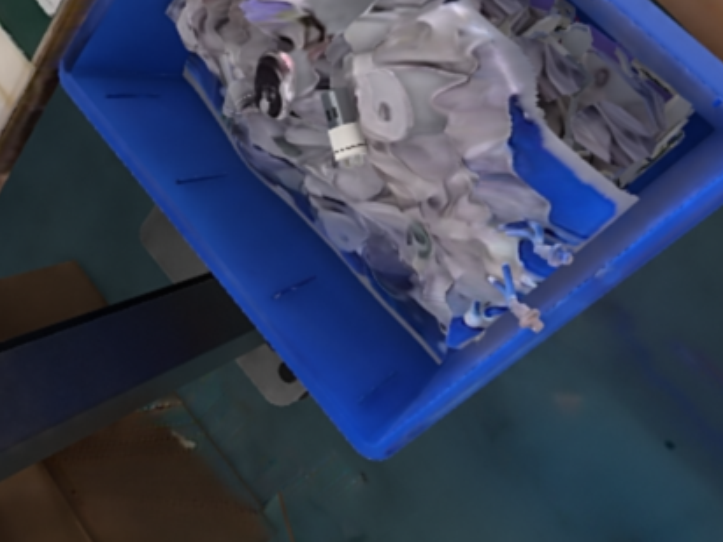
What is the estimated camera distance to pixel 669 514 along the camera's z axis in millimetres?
1322

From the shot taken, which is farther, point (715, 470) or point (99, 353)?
point (715, 470)

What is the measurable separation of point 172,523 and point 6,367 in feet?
2.93

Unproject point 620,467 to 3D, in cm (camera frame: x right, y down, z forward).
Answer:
(42.9, 33.1, 133.9)

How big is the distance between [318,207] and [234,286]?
0.16 metres

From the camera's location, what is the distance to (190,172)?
0.77m

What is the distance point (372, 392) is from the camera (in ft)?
2.36

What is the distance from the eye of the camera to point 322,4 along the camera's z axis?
0.64m

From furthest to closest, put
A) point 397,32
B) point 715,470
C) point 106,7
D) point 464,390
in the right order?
point 715,470 > point 106,7 > point 464,390 > point 397,32

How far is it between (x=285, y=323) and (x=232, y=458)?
110.5 centimetres

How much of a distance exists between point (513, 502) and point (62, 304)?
3.543 ft

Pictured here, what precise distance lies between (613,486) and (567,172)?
0.96m

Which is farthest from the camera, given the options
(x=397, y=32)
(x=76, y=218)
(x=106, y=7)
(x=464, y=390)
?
(x=76, y=218)

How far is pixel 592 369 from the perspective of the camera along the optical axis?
52.08 inches

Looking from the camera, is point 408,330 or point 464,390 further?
point 408,330

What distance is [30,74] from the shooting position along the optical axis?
721 mm

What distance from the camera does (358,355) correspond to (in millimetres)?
754

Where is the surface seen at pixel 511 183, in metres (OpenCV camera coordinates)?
(0.110, -0.067, 0.572)

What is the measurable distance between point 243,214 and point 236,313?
11.06 inches

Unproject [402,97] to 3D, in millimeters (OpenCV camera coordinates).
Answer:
(31, -136, 577)

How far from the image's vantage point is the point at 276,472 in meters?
1.66

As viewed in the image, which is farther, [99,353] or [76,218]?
[76,218]

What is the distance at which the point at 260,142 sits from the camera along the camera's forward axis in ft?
2.38
